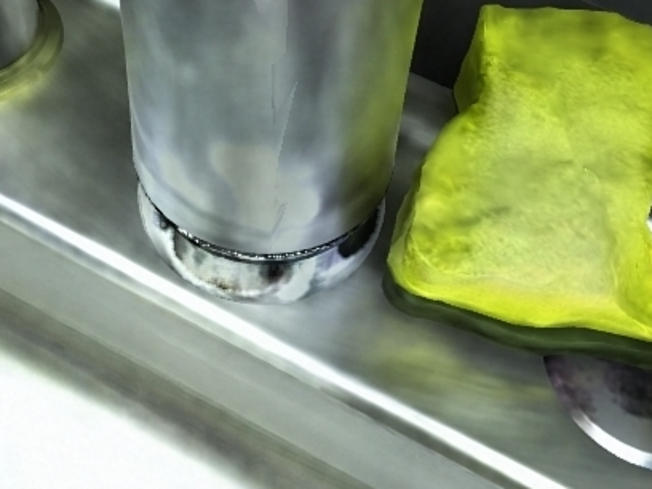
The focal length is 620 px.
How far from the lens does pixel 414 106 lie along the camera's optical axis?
0.579ft

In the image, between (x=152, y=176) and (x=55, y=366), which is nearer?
(x=152, y=176)

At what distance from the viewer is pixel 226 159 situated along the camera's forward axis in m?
0.107

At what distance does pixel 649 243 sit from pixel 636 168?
0.019m

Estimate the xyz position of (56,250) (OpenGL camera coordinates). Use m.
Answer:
(-0.068, -0.001, -0.152)

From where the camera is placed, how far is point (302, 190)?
0.115m

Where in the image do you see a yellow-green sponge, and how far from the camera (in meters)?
(566, 256), 0.132 meters

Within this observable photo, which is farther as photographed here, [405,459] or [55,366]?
[55,366]

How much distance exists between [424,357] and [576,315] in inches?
1.34

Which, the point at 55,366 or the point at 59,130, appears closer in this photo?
the point at 59,130

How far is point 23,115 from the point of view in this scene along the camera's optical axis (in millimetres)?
164

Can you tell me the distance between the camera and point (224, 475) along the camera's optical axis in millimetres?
236

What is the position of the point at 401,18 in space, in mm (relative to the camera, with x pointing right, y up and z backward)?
(11, 34, -96)

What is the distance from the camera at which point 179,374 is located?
21.4 cm

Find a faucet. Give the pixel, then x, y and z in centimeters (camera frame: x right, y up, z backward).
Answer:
(178, 251), at (-3.4, -0.2, -14.0)

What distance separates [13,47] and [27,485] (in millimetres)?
167

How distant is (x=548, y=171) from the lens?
14.5 cm

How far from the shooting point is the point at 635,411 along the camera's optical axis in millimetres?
142

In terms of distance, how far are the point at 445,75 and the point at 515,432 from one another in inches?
4.23
